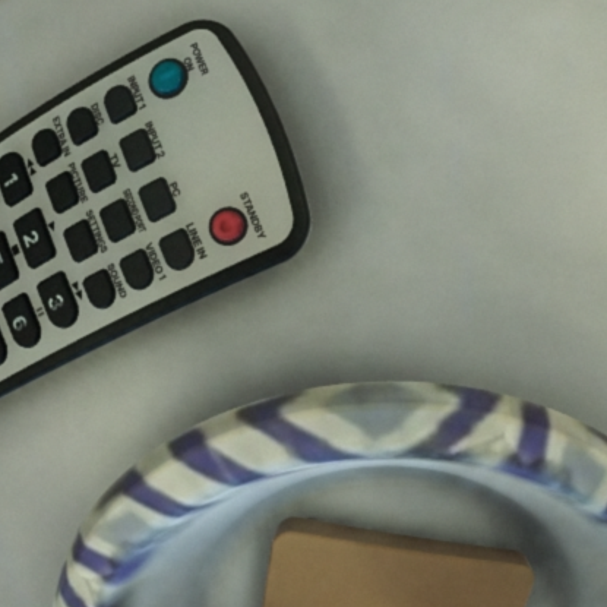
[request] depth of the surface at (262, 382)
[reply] The camera is 12.8 centimeters from the surface at (262, 382).
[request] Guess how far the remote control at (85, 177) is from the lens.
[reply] About 10.4 centimeters from the camera.
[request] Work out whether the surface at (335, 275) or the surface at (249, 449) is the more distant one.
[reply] The surface at (335, 275) is the more distant one.
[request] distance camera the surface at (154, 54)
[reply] About 10.2 centimeters from the camera.
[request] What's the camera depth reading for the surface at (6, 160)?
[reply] The surface at (6, 160) sits about 10.5 centimeters away.
